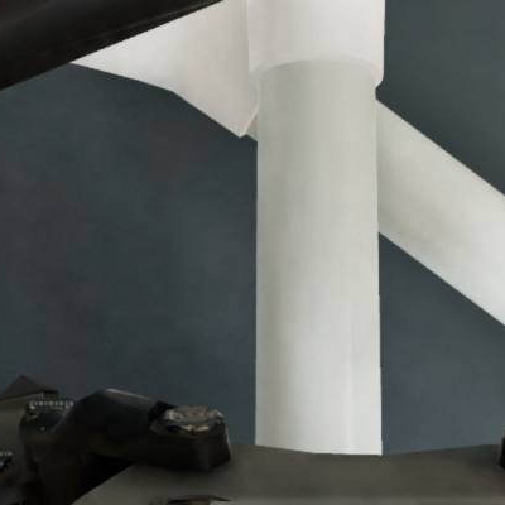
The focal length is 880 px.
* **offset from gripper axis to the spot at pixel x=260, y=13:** 1.5 cm left, 8.8 cm up
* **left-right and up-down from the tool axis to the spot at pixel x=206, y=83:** 2.8 cm left, 7.4 cm up
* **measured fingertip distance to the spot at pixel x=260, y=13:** 9.0 cm
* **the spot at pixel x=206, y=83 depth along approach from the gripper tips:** 2.8 cm
